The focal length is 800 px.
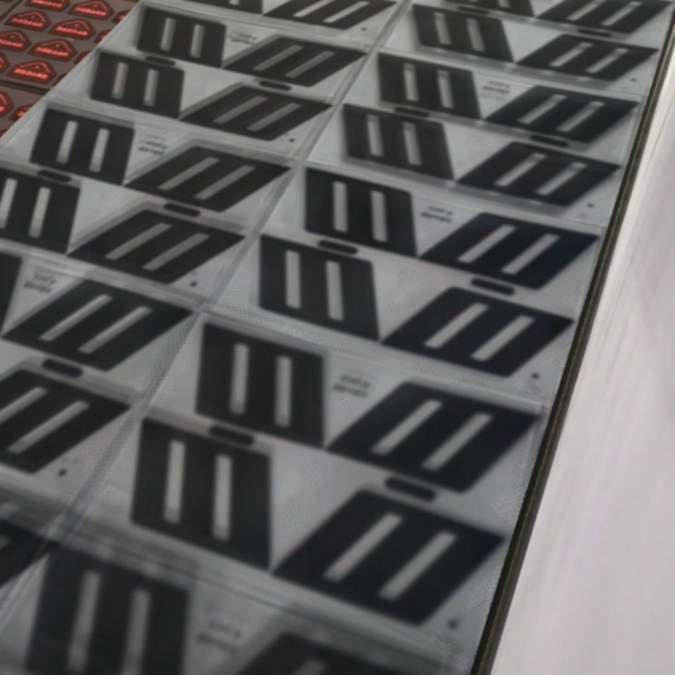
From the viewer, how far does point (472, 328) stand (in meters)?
0.42

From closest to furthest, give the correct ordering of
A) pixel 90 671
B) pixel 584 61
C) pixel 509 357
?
pixel 90 671, pixel 509 357, pixel 584 61

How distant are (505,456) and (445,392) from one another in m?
0.04

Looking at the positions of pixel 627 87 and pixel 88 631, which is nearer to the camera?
pixel 88 631

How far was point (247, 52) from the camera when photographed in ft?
1.93

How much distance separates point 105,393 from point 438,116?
28.7cm

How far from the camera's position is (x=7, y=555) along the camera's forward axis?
35.6 cm

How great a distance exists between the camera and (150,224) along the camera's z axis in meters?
0.48

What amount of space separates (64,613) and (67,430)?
3.65 inches

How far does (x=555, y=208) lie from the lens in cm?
47.7

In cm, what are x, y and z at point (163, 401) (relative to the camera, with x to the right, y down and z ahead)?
(-8.9, 3.2, 40.4)

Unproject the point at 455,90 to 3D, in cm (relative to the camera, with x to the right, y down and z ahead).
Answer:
(8.2, -17.2, 55.2)

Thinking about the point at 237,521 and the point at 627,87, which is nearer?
the point at 237,521

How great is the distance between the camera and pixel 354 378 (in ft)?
1.34

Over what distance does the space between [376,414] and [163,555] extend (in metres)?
0.12

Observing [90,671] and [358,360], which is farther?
[358,360]

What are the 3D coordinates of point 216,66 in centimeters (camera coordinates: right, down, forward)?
(-8.8, -19.7, 57.8)

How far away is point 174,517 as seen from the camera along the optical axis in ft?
1.20

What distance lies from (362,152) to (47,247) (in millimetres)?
204

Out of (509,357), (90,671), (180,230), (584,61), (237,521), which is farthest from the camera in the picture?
(584,61)

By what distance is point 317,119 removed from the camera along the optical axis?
536 mm

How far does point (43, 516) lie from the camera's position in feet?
1.21

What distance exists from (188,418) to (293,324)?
0.08 m
